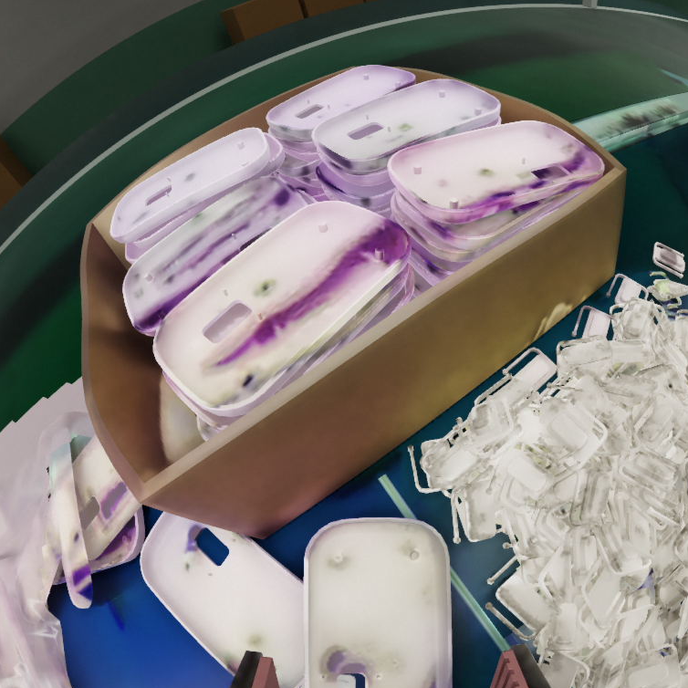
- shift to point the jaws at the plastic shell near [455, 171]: Right by 0.030 meters; up by 0.150 meters.
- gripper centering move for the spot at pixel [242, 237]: Left by 0.058 meters; up by 0.127 meters.
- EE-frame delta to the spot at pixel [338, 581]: Left by 0.015 meters; up by 0.006 meters; forward by 0.034 meters.
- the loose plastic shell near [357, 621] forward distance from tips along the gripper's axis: 0.026 meters.
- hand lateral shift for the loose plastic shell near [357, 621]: Left by 0.008 meters.
